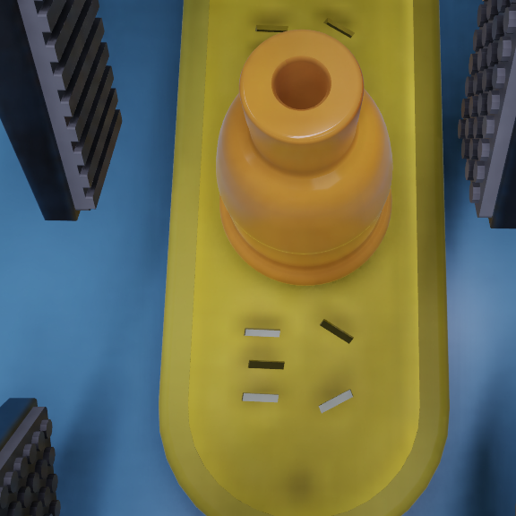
forward gap from the fingertips along the tool axis to the spot at column 471, row 415 (meters): 0.032
tool tip to the spot at column 150, row 339 along axis (meters): 0.041
lateral and vertical TCP move to the spot at column 58, row 489 (meters): 0.053 left / 0.028 down
